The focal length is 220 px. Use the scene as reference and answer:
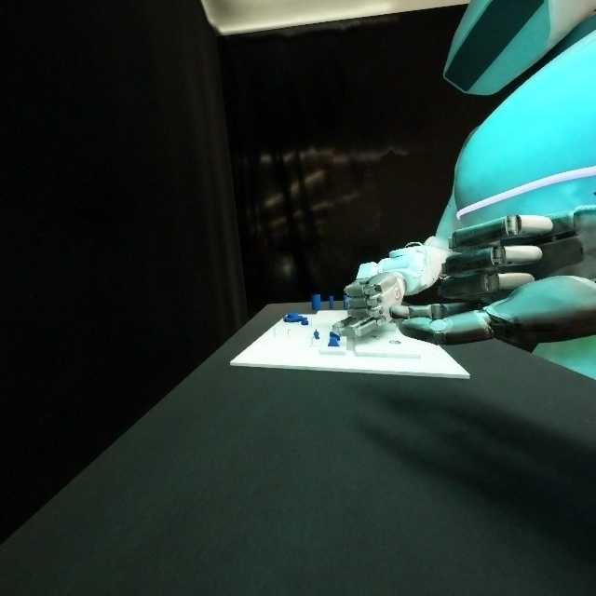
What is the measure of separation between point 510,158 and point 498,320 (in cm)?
36.6

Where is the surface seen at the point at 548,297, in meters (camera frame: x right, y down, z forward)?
(0.159, 0.000, 0.140)

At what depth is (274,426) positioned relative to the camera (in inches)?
9.72

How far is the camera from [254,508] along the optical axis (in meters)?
0.163

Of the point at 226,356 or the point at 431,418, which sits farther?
the point at 226,356

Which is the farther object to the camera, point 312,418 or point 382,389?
point 382,389

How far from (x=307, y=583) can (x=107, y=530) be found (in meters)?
0.143

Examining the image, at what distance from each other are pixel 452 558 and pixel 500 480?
0.266ft

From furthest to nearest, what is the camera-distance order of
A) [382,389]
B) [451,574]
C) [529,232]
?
[382,389] → [529,232] → [451,574]

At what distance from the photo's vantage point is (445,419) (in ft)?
0.794

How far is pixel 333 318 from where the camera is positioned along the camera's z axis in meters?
0.624

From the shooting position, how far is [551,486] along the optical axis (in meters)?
0.167

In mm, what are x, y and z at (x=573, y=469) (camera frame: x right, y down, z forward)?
(223, 140, 179)

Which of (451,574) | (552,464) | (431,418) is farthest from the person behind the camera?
(431,418)

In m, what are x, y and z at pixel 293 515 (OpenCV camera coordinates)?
(-0.003, 0.156, 0.158)

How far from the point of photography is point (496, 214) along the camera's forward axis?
1.298 feet

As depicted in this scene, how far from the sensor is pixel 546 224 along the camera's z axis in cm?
16.1

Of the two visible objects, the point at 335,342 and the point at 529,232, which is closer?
the point at 529,232

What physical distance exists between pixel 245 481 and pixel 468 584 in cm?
15.2

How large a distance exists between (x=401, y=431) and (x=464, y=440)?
0.181 feet

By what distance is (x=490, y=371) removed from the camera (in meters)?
0.337

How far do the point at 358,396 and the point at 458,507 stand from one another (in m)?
0.141

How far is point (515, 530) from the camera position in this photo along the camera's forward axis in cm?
14.2
